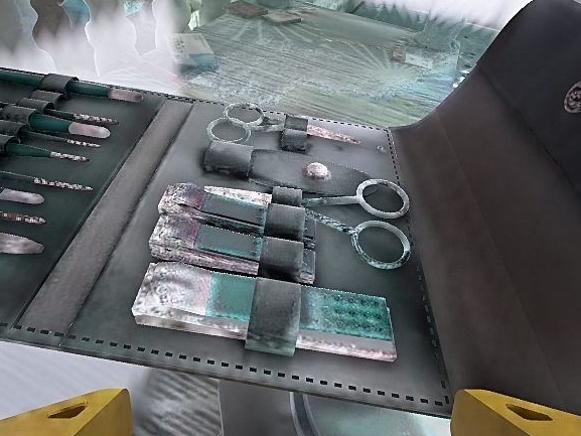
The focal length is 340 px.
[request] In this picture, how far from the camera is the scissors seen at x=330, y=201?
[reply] 5.2 inches
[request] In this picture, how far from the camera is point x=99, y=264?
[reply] 4.0 inches
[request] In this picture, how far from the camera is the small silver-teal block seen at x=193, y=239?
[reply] 4.0 inches
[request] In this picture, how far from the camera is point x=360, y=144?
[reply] 6.6 inches
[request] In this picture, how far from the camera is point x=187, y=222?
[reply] 4.1 inches
